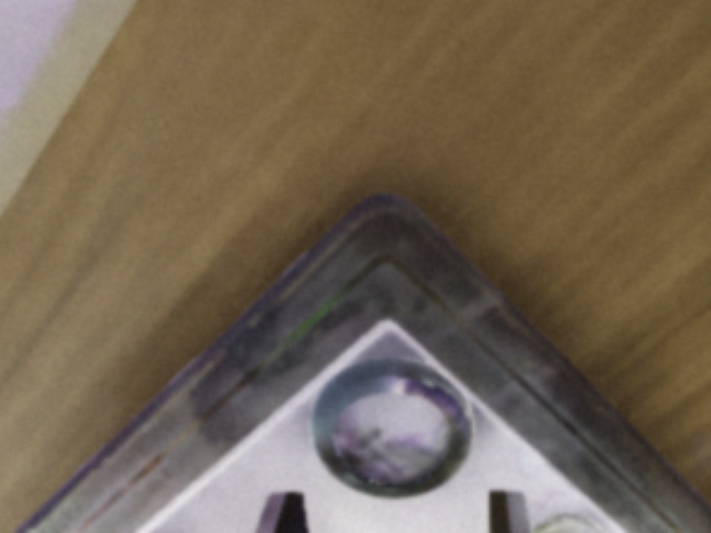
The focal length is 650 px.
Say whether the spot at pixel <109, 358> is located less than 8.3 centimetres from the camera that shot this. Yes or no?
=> no
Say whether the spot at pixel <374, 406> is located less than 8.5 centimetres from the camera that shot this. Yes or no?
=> no
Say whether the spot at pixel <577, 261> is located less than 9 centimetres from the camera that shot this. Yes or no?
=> no
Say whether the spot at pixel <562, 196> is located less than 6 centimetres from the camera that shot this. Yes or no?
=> no
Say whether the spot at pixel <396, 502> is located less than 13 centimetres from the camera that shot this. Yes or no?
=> no
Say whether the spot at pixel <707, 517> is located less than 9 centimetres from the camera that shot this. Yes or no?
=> no
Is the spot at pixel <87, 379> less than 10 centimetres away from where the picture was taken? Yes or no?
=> no
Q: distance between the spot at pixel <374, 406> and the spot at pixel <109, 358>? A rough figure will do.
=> ~6 centimetres
